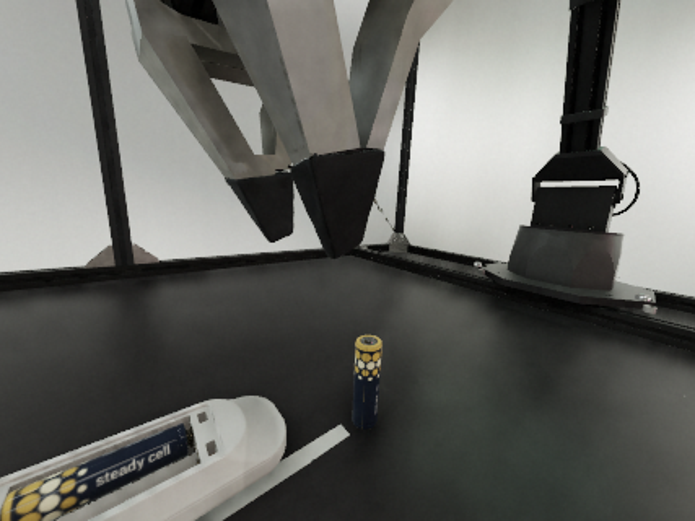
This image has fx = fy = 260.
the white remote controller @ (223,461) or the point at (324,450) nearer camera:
The white remote controller @ (223,461).
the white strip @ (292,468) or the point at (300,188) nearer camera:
The point at (300,188).
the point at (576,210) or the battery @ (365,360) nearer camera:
The battery @ (365,360).
